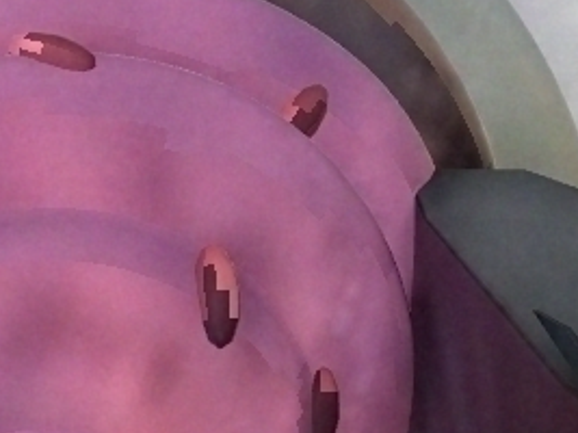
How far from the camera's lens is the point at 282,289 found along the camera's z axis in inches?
2.58

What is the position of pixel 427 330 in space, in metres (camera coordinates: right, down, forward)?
(0.007, 0.006, 0.072)

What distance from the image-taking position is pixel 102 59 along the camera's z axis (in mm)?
66

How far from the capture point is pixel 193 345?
0.061 meters

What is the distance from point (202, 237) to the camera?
0.209 feet

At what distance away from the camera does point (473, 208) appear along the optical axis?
7.3 cm

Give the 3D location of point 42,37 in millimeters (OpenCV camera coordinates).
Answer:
(-12, -9, 65)

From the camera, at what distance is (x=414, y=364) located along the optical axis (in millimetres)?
75

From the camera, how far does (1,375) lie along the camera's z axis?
59 mm

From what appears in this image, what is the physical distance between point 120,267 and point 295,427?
0.012 metres

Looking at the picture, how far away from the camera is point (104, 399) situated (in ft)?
0.197

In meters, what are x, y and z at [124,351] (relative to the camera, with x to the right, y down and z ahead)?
(-0.007, 0.006, 0.060)

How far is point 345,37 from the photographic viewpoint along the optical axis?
77 millimetres
